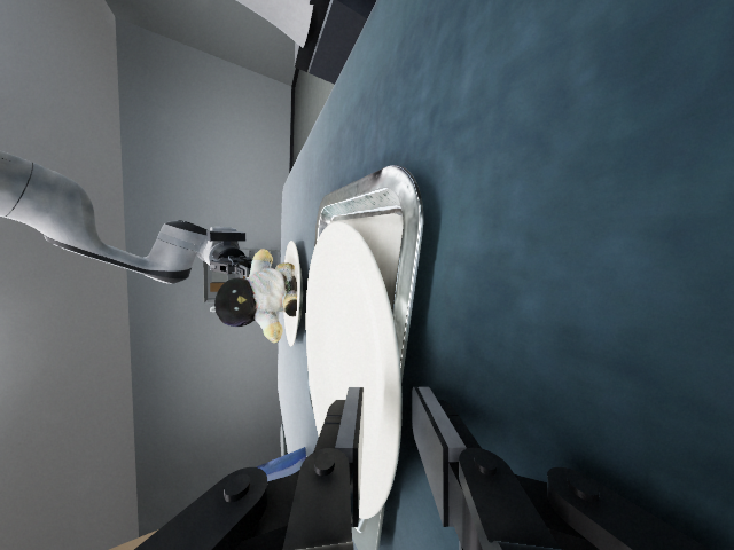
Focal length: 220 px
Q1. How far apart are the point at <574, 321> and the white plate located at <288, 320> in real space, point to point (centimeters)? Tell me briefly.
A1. Looks like 48.9 cm.

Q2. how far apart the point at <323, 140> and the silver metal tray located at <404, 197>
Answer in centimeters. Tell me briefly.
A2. Roughly 23.8 cm in a straight line.

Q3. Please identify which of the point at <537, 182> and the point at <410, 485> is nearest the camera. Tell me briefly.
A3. Looks like the point at <537, 182>.

